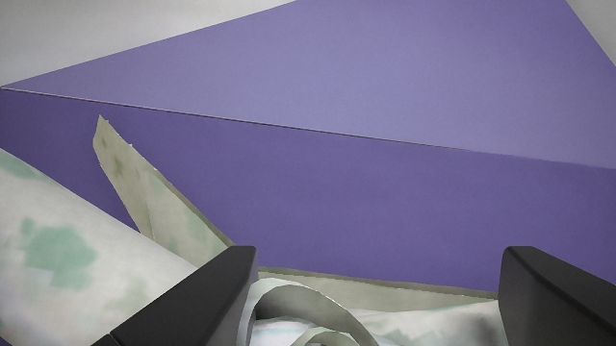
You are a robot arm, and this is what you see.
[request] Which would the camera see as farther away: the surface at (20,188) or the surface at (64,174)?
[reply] the surface at (64,174)
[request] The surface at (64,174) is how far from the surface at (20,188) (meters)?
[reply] 0.118 meters
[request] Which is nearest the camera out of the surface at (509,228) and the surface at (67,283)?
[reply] the surface at (67,283)
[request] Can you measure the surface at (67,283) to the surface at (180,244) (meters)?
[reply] 0.060 meters
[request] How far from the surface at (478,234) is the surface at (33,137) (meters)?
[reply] 0.162 meters
